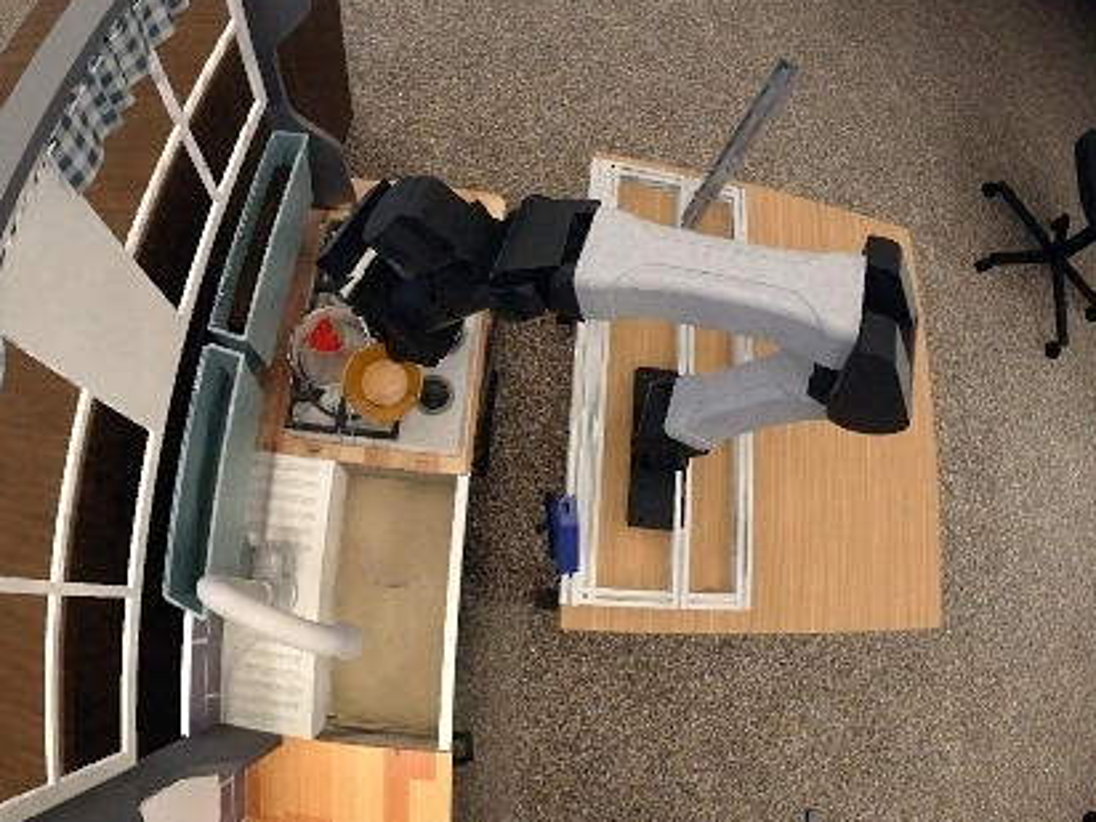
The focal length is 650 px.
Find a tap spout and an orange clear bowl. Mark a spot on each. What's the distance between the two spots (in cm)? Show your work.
Tap spout: pixel (216, 594), depth ≈ 42.0 cm
Orange clear bowl: pixel (371, 389), depth ≈ 62.4 cm
Difference across the image ≈ 17.8 cm
Depth difference = 62.4 - 42.0 = 20.4 cm
Distance = sqrt(difference across the image^2 + depth difference^2) = sqrt(17.8^2 + 20.4^2) = 27.1 cm
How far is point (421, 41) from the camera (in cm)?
148.2
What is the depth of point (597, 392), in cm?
77.9
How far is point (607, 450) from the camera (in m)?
0.779
